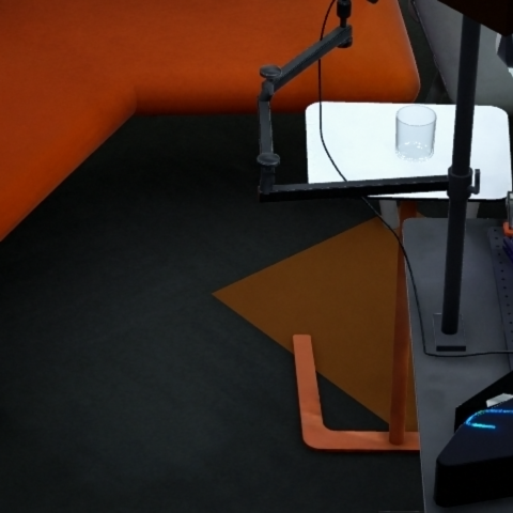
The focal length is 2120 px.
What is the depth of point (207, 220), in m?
5.177
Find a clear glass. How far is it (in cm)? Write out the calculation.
Position in the image: (421, 146)
Endpoints: (416, 104), (416, 162)
Size in the image = 162 - 104 = 58 px
Physical size ~ 11.8 cm
Depth = focal length * physical size / size in the image = 2120 * 11.8 / 58 = 431.3 cm
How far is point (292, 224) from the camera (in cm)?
517.1
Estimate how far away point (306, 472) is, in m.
4.411
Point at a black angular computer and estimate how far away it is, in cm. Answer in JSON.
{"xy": [471, 462], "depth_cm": 317.5}
